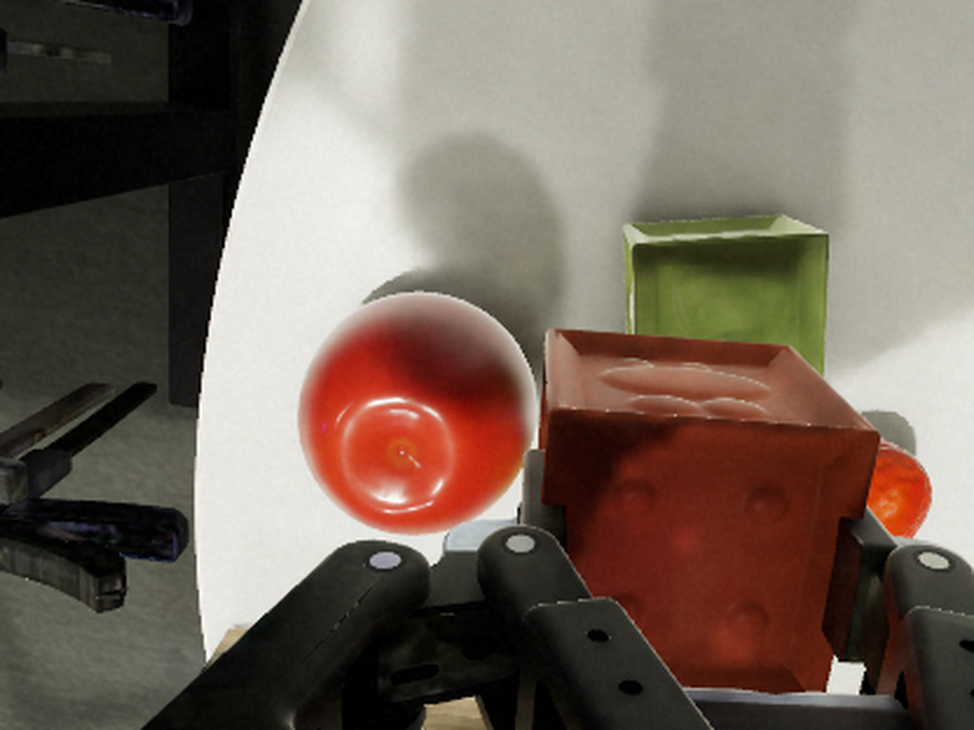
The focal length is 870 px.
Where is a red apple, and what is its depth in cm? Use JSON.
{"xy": [415, 403], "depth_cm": 23.7}
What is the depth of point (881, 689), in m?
0.12
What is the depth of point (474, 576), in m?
0.12
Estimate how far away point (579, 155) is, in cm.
28.2
